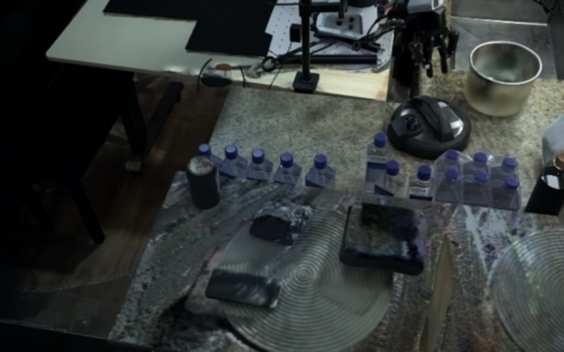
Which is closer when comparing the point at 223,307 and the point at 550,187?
the point at 223,307

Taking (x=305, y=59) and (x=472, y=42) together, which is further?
(x=472, y=42)

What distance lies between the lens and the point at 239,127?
5.690ft

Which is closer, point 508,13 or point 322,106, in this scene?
point 322,106

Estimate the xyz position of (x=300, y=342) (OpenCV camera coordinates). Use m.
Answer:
(0.036, 0.321, 1.141)

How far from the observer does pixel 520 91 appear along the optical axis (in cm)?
164.7

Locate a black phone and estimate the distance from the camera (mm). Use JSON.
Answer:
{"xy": [267, 293], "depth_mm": 1206}

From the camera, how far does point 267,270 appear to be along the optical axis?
1.253m

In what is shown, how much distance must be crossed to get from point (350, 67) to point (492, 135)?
57.7 cm

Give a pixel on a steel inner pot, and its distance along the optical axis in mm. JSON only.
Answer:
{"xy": [493, 56], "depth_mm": 1775}

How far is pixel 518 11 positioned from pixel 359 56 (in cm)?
68.9

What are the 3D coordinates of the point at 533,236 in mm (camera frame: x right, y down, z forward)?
(545, 131, 1286)

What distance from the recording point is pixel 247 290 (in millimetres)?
1211

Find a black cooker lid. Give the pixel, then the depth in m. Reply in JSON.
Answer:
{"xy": [454, 130], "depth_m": 1.625}

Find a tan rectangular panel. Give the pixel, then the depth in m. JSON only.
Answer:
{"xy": [436, 317], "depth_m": 1.075}

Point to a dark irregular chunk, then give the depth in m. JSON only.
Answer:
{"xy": [290, 216], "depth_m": 1.295}

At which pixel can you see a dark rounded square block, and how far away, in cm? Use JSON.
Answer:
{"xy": [377, 245], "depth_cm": 122.7}

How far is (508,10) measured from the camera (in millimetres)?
2248

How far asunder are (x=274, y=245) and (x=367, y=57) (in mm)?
980

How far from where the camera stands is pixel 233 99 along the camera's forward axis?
5.964 ft

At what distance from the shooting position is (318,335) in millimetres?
1150

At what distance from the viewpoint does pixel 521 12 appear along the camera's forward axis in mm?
2246

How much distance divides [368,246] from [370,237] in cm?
2.6
